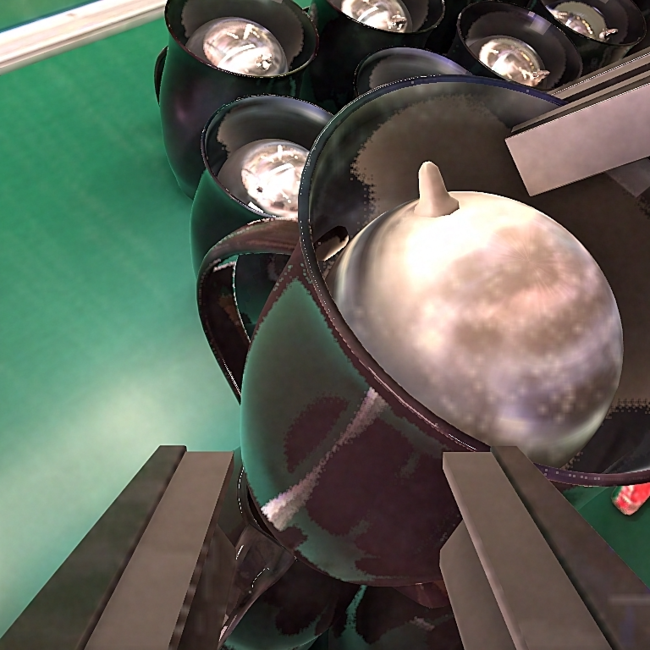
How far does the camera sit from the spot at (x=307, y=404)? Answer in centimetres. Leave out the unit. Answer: 20.5
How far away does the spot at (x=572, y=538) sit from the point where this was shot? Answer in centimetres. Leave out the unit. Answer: 8.7
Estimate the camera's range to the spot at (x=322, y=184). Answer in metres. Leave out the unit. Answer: 0.204
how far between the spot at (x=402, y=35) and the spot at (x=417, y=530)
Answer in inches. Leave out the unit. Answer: 22.5
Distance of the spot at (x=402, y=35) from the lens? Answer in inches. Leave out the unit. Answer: 26.8
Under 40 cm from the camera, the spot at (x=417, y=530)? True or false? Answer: true
